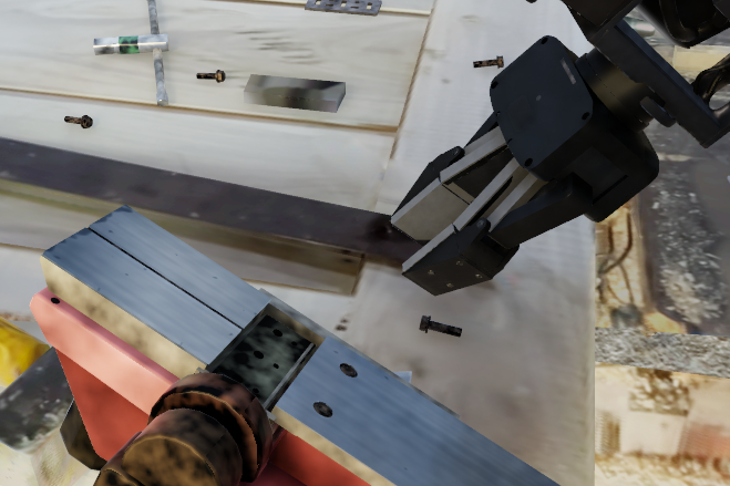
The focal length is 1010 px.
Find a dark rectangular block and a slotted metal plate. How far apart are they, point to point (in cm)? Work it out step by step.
Dark rectangular block: at (324, 93), depth ~ 80.0 cm
Slotted metal plate: at (332, 3), depth ~ 93.6 cm
Gap in the image plane ~ 9.6 cm
Depth gap = 93.6 - 80.0 = 13.6 cm
Total distance = sqrt(gap in the image plane**2 + depth gap**2) = sqrt(9.6**2 + 13.6**2) = 16.6 cm
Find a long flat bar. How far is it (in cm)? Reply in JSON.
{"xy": [4, 153], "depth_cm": 75.0}
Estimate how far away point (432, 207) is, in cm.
55.7
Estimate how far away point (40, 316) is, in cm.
42.0
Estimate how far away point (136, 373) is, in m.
0.411
